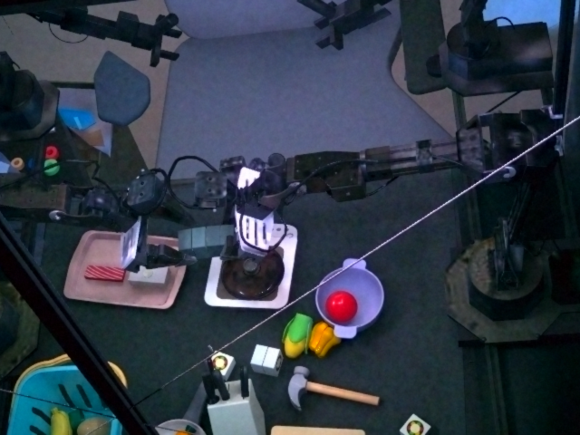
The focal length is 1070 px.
What is the depth value of the spot at pixel 565,302?
(A) 107 cm
(B) 180 cm

(B)

Give an estimate of the distance between the spot at pixel 372,427 and the toy hammer at 297,381.
(A) 5 cm
(B) 8 cm
(C) 15 cm

(C)

What's the as-the-crow-flies distance from the white toy stove at 277,299 to the grey-green block at 201,236?
(A) 46 cm
(B) 27 cm

(B)

